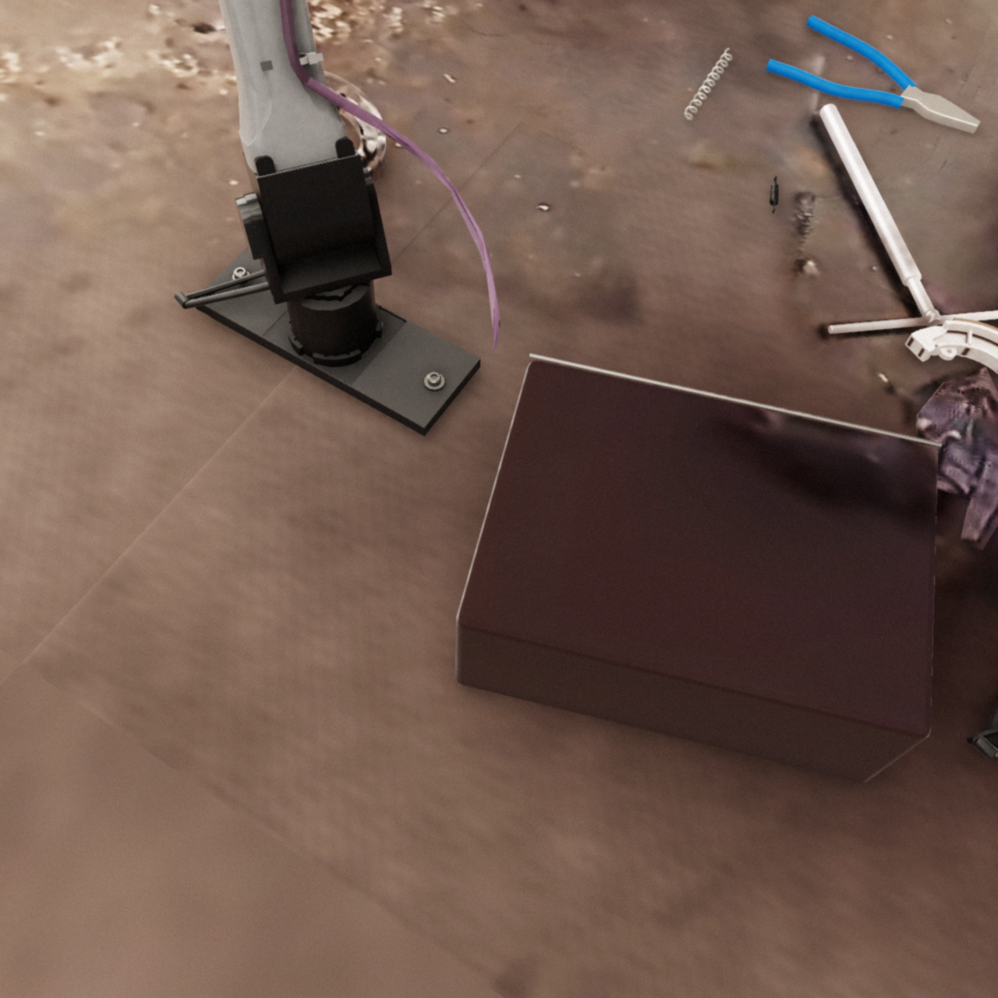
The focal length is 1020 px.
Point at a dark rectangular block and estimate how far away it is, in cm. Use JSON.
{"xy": [645, 532], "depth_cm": 59.1}
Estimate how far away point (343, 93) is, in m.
0.888
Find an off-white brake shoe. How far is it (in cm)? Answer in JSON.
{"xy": [957, 331], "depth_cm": 78.3}
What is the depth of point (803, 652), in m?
0.557
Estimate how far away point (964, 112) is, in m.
0.919
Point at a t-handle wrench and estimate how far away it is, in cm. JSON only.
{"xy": [826, 115], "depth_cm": 90.7}
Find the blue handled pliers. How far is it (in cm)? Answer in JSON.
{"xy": [970, 124], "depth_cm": 91.3}
